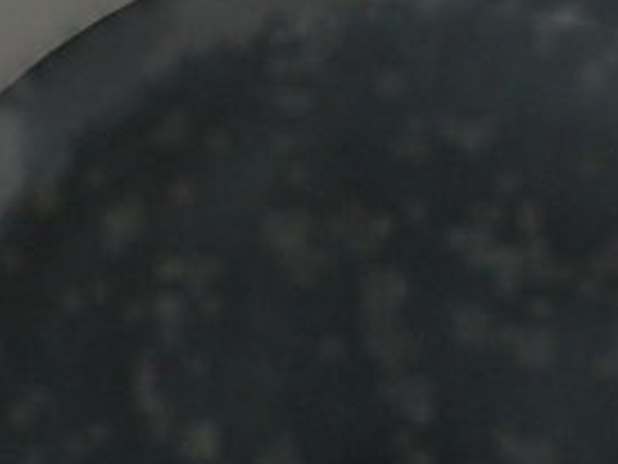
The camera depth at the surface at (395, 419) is 0.343m.
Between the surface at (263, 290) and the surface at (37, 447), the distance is 0.042m.
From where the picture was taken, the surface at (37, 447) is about 0.314m away.
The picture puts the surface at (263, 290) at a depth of 0.333m.
